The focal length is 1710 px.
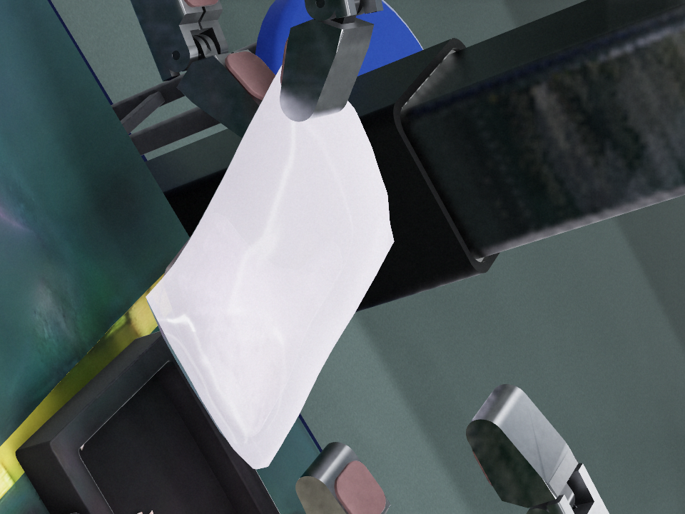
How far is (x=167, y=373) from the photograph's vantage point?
0.94 meters

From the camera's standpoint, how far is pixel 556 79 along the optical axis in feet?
3.71

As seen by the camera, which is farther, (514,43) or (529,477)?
(514,43)

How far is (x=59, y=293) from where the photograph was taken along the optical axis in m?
0.92

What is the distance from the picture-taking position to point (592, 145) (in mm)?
1144

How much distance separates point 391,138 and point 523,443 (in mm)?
417

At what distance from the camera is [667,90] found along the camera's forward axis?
1.10 meters

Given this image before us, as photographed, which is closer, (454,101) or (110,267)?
(110,267)

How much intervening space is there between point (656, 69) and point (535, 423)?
35.0cm

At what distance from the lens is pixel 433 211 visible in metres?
1.21

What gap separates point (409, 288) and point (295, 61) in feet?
1.44

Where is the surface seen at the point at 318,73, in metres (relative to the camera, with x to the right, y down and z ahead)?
(-0.012, -0.090, 0.836)

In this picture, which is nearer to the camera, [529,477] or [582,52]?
[529,477]

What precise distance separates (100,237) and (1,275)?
0.271 feet

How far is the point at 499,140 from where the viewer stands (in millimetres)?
1170

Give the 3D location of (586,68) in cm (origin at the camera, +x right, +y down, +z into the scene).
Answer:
(15.9, -12.3, 111.7)

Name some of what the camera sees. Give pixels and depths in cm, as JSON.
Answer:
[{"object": "translucent bag", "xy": [225, 290], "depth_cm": 79.8}]

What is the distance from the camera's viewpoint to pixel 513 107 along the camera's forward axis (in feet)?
3.78
